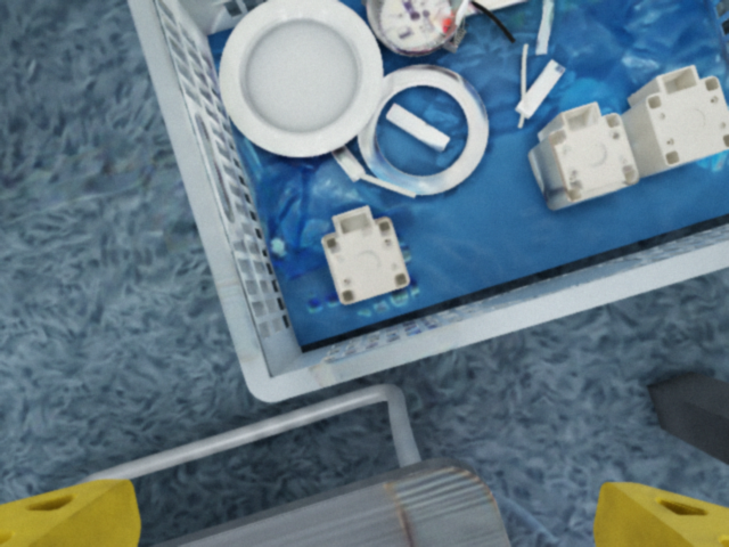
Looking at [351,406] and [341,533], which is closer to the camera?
[341,533]

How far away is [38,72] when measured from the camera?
0.471m

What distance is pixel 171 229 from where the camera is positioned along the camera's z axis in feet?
1.535

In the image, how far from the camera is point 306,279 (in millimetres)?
444

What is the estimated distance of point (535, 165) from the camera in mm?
444

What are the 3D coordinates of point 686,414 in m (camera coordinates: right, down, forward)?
(0.261, 0.114, 0.394)

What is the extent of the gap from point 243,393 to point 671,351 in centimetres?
39.9

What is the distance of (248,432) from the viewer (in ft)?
1.501

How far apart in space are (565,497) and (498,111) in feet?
1.202

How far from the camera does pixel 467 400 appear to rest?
1.481 feet

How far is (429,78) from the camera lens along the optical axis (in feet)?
1.472

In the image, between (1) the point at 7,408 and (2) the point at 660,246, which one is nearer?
(2) the point at 660,246

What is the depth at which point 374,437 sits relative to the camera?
45.7 centimetres

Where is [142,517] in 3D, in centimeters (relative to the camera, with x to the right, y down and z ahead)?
(-21.3, 23.5, 46.7)

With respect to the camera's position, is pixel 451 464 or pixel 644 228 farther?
pixel 644 228

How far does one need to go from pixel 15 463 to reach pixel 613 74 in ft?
2.214

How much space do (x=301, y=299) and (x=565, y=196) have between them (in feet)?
0.801
